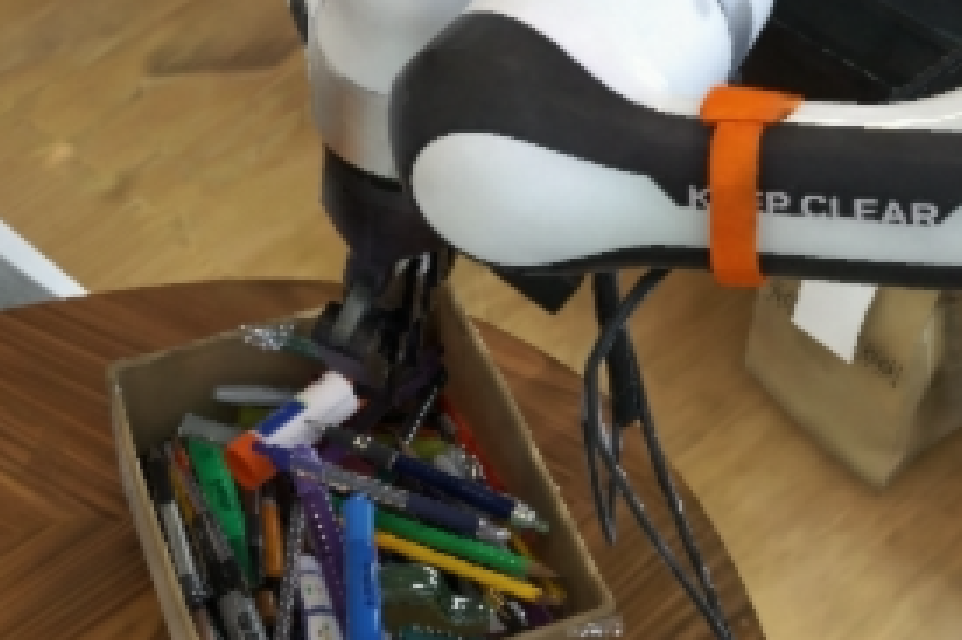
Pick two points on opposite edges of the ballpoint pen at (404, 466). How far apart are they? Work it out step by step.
True size ≈ 14.0 cm
Edges: (304, 424), (551, 527)
Size in the image = √((551 − 304)² + (527 − 424)²) = 268 px
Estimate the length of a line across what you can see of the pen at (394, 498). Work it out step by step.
True size ≈ 13.9 cm
Edges: (252, 448), (508, 538)
Size in the image = √((508 − 252)² + (538 − 448)²) = 271 px
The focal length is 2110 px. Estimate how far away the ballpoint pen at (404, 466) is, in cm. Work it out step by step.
Depth = focal length × true size / size in the image = 2110 × 14.0 / 268 = 110.2 cm
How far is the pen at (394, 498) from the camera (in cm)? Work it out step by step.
Depth = focal length × true size / size in the image = 2110 × 13.9 / 271 = 108.2 cm
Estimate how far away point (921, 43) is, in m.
2.168
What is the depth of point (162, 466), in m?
1.147
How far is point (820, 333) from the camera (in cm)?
226.5
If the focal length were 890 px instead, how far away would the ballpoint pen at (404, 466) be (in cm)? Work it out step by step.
Depth = focal length × true size / size in the image = 890 × 14.0 / 268 = 46.5 cm
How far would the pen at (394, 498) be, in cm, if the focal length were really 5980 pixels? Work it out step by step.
Depth = focal length × true size / size in the image = 5980 × 13.9 / 271 = 306.7 cm
